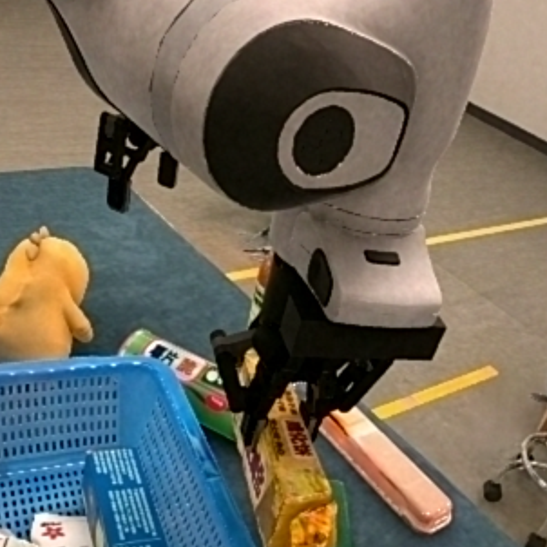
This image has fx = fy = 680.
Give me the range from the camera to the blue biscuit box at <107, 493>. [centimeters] 57.3 cm, roughly.
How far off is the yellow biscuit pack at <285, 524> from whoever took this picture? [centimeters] I'd say 45.2 cm.
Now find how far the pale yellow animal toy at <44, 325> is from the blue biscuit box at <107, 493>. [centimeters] About 25.1 cm.
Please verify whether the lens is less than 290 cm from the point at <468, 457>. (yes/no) Yes.
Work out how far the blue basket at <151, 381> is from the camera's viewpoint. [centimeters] Approximately 67.8 cm.
